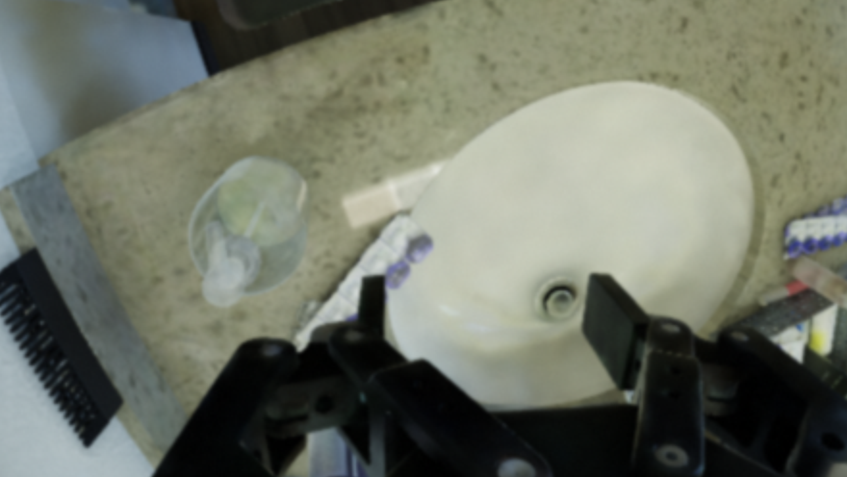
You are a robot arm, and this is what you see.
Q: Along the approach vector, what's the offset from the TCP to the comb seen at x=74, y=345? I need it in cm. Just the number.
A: 15.8
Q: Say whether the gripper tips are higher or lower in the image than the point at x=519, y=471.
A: higher
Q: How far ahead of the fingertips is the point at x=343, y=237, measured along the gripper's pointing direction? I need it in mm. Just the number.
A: 270
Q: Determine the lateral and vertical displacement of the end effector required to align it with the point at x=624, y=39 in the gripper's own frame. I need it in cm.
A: right: 17.2, then up: 10.9
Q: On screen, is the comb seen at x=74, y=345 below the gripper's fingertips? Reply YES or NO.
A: YES
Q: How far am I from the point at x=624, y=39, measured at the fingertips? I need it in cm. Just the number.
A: 35.3
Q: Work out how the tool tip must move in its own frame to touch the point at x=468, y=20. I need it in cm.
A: right: 3.2, then up: 11.2, then forward: 27.5
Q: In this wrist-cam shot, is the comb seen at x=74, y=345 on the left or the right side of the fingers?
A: left
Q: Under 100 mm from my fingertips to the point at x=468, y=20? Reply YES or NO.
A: NO
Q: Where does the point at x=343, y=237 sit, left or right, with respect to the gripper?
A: left
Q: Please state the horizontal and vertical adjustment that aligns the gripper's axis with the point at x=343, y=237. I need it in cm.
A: left: 6.9, then down: 6.7
